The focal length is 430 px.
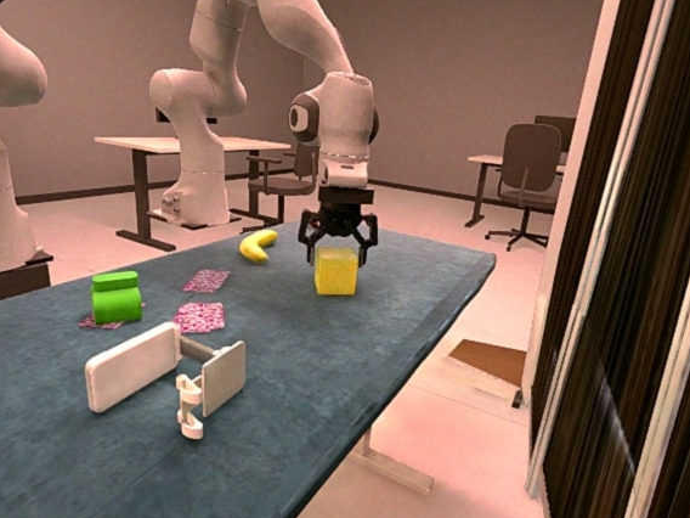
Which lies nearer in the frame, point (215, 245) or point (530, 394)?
point (215, 245)

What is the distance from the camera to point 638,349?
702 millimetres

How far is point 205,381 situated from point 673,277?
642 millimetres

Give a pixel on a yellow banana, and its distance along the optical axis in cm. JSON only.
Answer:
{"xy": [266, 237], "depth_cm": 101.8}

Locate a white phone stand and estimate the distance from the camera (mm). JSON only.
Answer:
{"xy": [156, 359], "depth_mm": 512}

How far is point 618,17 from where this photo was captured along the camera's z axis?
1227 mm

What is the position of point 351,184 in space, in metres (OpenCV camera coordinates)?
(0.011, -0.119, 0.679)

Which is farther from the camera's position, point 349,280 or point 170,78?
point 170,78

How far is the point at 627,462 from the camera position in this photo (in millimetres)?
677

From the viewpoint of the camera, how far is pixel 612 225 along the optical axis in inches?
39.18

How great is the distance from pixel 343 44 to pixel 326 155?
0.282m

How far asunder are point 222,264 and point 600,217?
908 millimetres

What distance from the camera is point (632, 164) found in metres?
0.936

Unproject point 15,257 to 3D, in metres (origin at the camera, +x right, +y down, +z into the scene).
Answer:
(-0.602, -0.004, 0.802)

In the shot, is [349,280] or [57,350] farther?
[349,280]

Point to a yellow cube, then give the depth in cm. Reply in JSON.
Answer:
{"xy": [344, 260], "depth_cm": 77.7}

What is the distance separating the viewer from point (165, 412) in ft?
1.543

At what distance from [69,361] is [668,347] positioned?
791 mm

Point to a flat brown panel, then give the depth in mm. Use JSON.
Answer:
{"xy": [491, 355], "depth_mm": 2066}

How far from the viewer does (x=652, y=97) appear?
0.873m

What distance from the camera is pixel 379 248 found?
1099 mm

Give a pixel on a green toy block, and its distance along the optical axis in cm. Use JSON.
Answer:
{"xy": [111, 298], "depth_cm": 63.4}
